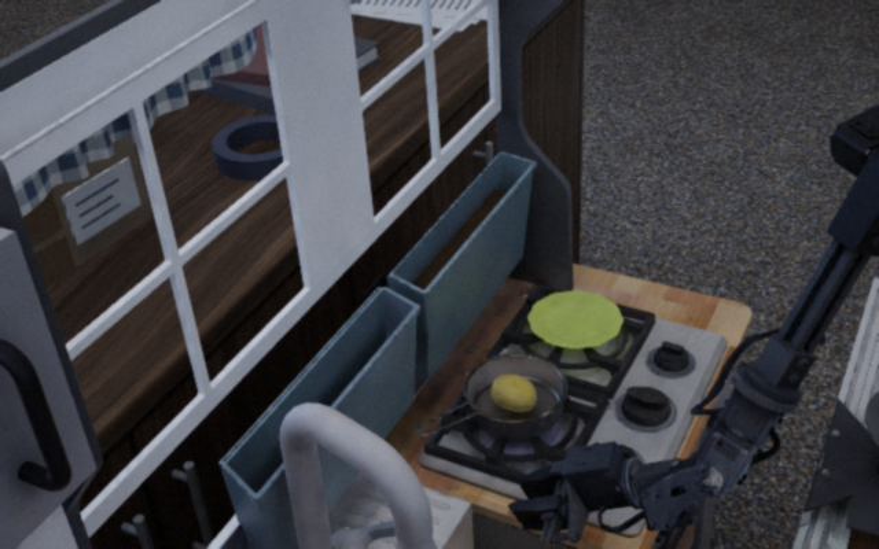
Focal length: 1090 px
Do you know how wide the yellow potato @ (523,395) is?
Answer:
0.04 meters
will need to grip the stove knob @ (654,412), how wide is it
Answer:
0.05 meters
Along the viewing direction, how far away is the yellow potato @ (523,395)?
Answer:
1.01 meters
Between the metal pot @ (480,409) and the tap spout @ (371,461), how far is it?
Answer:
0.35 meters
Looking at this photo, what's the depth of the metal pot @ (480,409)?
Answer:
1.04 meters
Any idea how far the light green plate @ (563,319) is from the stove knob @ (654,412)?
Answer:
0.15 meters
